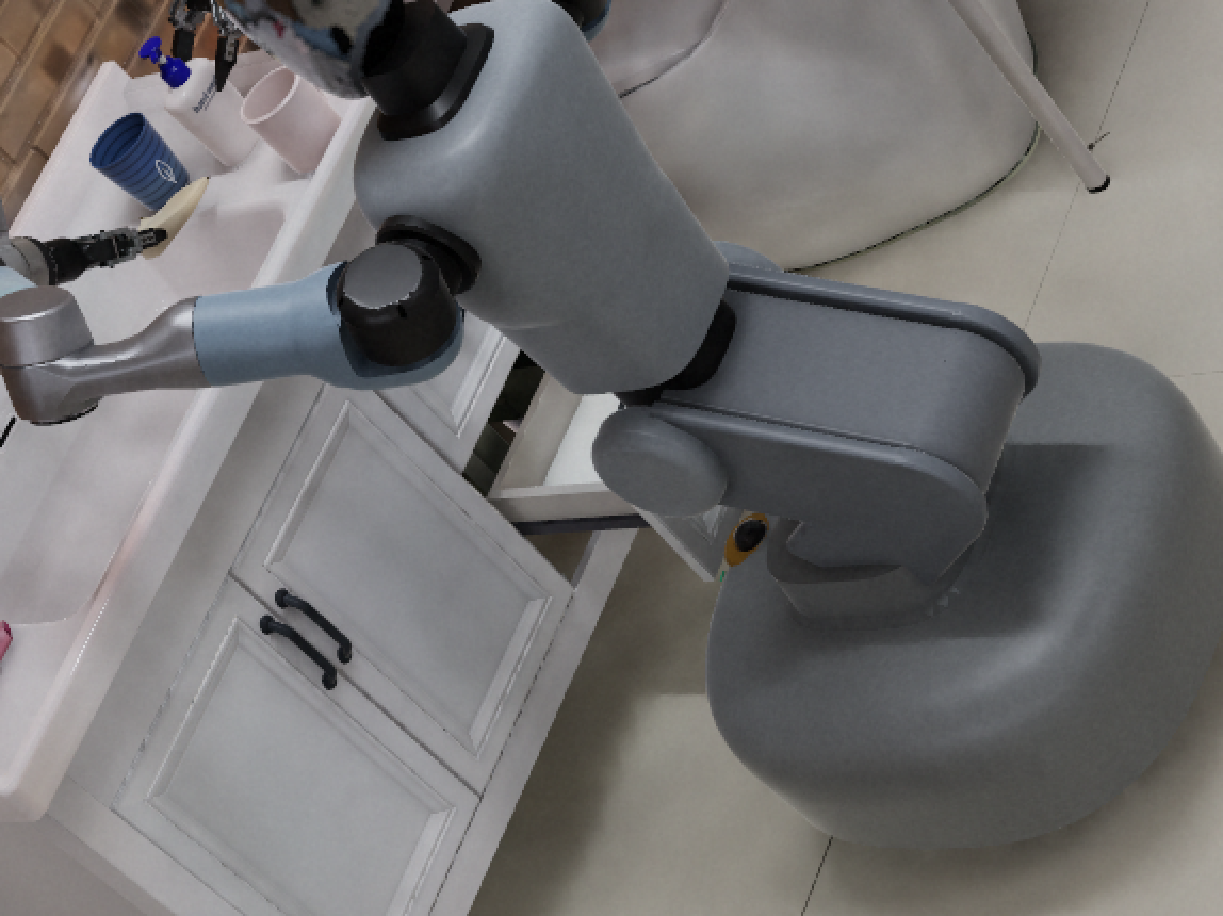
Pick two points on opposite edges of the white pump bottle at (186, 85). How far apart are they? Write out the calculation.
True span ≈ 17.2 cm
Opposite edges: (145, 43), (252, 151)
Span in pixels = √((252 - 145)² + (151 - 43)²) = 152 px
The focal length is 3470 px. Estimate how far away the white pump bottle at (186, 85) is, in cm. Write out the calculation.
Depth = focal length · true span / span in pixels = 3470 · 17.2 / 152 = 392.7 cm
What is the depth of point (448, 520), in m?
3.941
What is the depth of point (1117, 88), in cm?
442.3
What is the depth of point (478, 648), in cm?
397.0
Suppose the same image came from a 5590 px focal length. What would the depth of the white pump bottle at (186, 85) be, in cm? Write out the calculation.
Depth = focal length · true span / span in pixels = 5590 · 17.2 / 152 = 632.6 cm
